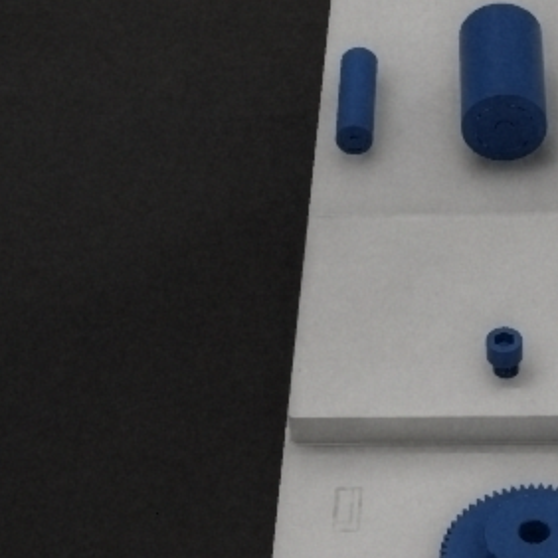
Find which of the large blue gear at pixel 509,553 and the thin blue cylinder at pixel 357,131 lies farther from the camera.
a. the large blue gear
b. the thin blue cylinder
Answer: b.
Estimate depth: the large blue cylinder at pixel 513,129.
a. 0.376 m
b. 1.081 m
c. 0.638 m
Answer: b.
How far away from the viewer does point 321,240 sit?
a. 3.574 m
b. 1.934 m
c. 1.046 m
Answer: c.
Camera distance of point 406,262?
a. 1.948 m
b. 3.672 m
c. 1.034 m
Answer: c.
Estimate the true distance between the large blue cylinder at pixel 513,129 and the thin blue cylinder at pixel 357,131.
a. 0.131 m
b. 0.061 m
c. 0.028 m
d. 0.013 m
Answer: b.
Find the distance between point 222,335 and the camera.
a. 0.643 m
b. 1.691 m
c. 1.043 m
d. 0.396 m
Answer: c.
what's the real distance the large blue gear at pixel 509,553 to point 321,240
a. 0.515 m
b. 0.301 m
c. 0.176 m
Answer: c.
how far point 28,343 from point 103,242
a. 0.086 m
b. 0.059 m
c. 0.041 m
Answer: b.
